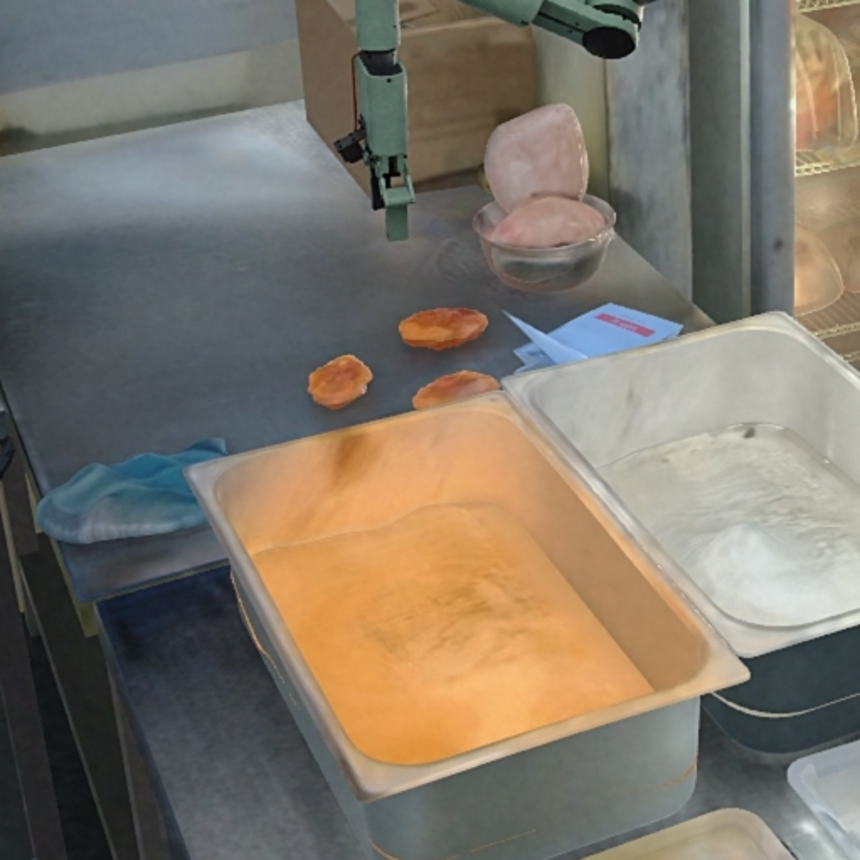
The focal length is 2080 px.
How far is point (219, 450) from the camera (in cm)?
224.2
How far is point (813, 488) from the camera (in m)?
2.091
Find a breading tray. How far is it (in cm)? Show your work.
Position in the image: (571, 704)
Edges: (291, 713), (631, 533)
Size in pixels = sqrt((631 - 291)^2 + (713 - 533)^2) = 385 px
Physical size: about 32.8 cm
Depth = focal length * physical size / size in pixels = 2080 * 32.8 / 385 = 177.2 cm
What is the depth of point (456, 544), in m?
2.005
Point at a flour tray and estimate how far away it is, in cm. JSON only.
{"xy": [844, 638], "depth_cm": 173.1}
